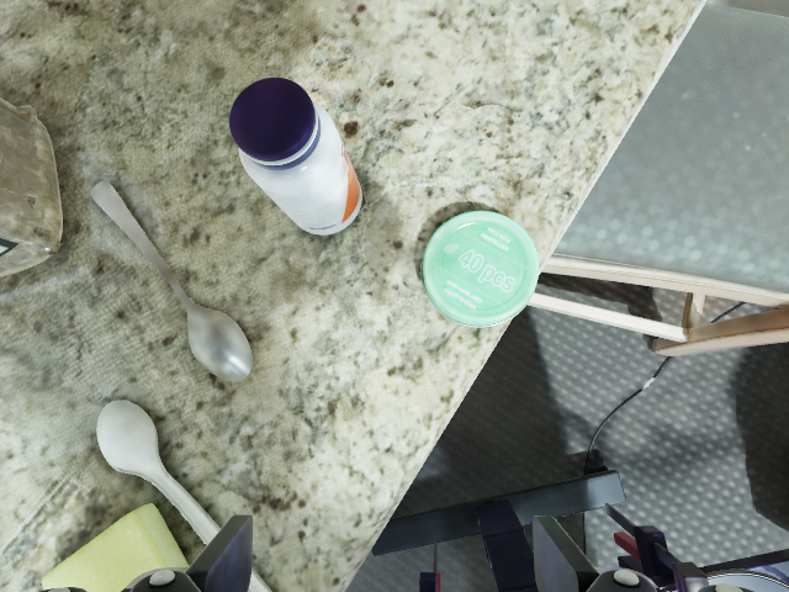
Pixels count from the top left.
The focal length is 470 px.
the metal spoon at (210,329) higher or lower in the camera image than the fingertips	higher
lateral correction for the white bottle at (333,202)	left
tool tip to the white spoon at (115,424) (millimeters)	221
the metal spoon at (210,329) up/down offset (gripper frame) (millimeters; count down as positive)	-66
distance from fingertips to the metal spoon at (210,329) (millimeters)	190
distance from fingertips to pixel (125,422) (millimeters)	216
